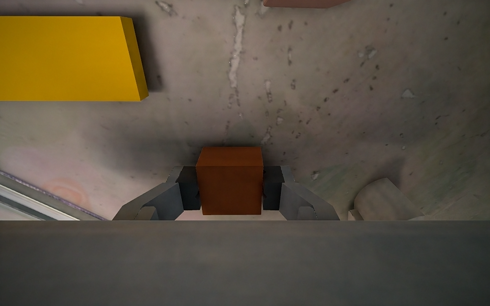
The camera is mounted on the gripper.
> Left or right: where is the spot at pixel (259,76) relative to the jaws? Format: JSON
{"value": "right"}
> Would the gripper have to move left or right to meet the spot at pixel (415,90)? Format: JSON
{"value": "right"}
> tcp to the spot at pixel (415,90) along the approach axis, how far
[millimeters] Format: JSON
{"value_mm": 8}
